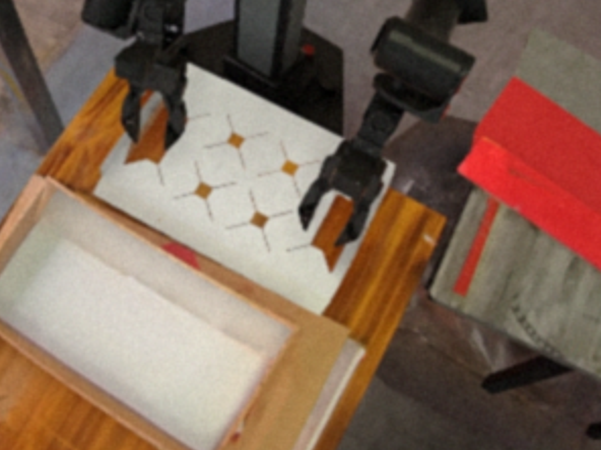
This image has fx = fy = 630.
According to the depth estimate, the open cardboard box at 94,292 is 100.1 cm from the camera.
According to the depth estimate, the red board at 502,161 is 118.5 cm from the camera.
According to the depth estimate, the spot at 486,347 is 161.1 cm from the camera.
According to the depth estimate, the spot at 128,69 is 82.7 cm from the camera.
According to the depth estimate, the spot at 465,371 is 155.9 cm from the camera.
